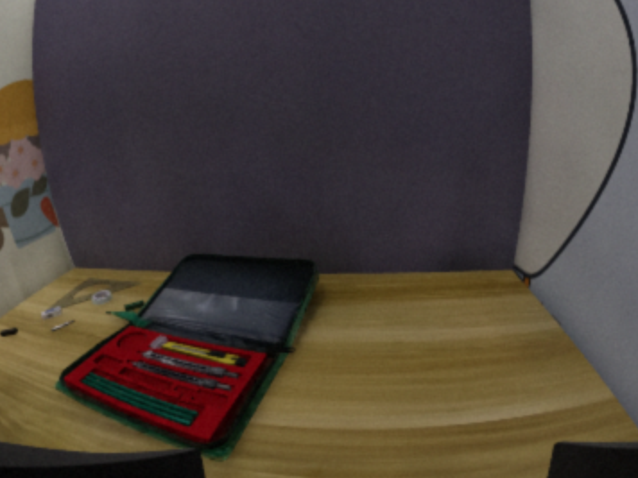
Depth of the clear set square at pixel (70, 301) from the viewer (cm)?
Around 58.5 cm.

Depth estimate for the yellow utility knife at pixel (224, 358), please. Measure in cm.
Around 40.7 cm.

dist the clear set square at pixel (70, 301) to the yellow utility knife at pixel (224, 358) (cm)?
Around 42.8 cm.

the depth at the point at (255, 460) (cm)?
Around 27.6 cm.

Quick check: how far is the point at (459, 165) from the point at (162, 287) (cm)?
Around 56.0 cm.

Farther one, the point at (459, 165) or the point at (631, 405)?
The point at (459, 165).

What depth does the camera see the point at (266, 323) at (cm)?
Around 48.0 cm.

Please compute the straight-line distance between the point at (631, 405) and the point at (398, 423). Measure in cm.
Around 26.1 cm.

